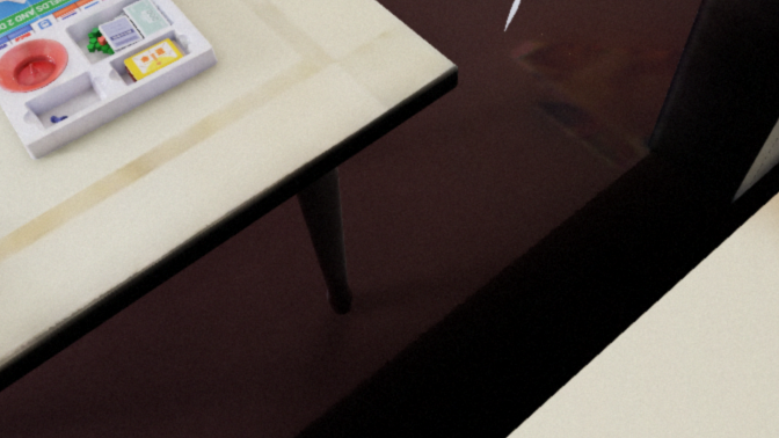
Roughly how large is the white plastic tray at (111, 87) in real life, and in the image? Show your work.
Actual size ≈ 27.3 cm
Edges: (4, 112), (185, 15)
Size in the image = √((185 − 4)² + (112 − 15)²) = 205 px
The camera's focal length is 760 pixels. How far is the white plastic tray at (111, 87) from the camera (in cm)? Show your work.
Distance = focal length × actual size ÷ size in the image = 760 × 27.3 ÷ 205 = 101.2 cm
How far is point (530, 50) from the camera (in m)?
2.085
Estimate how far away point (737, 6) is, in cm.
143.1
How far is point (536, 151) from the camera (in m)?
1.880
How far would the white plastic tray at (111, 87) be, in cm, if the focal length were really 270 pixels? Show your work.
Distance = focal length × actual size ÷ size in the image = 270 × 27.3 ÷ 205 = 36.0 cm
